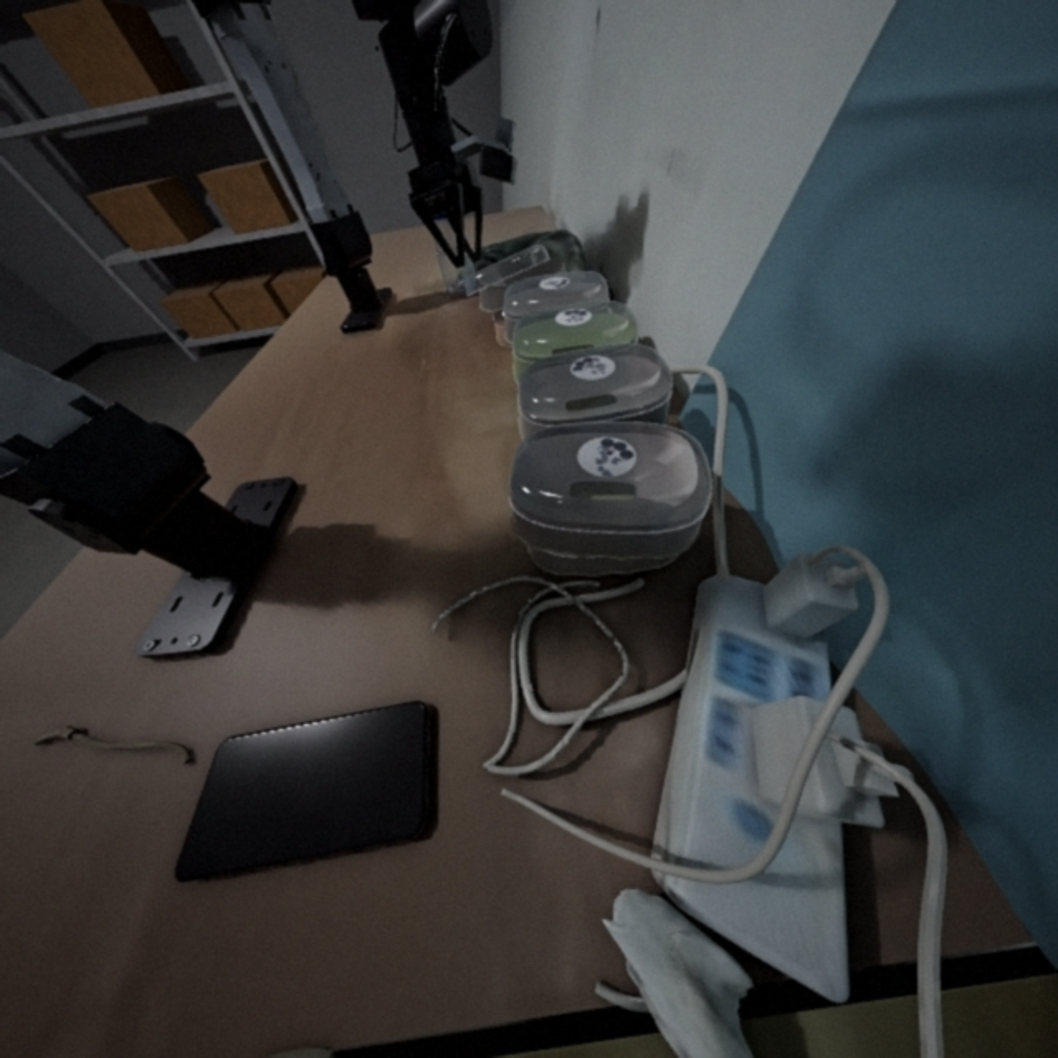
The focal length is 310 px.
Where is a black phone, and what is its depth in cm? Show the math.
Location: (386, 749)
Edge pixels: (195, 811), (427, 767)
Span in the image = √((427 − 195)² + (811 − 767)²) = 236 px
Real span ≈ 15.0 cm
Distance from the camera = focal length × real span ÷ span in the image = 310 × 15.0 ÷ 236 = 19.7 cm
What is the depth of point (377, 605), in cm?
27.7
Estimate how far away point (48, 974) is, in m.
0.171
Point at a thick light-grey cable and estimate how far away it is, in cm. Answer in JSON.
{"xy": [533, 610], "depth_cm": 25.0}
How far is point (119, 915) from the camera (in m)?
0.181
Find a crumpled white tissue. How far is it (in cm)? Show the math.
Location: (688, 972)
Edge pixels: (653, 1018), (712, 942)
Span in the image = √((712 − 653)² + (1018 − 942)²) = 96 px
Real span ≈ 4.0 cm
Distance from the camera = focal length × real span ÷ span in the image = 310 × 4.0 ÷ 96 = 12.9 cm
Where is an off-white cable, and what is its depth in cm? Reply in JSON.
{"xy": [817, 739], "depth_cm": 9.5}
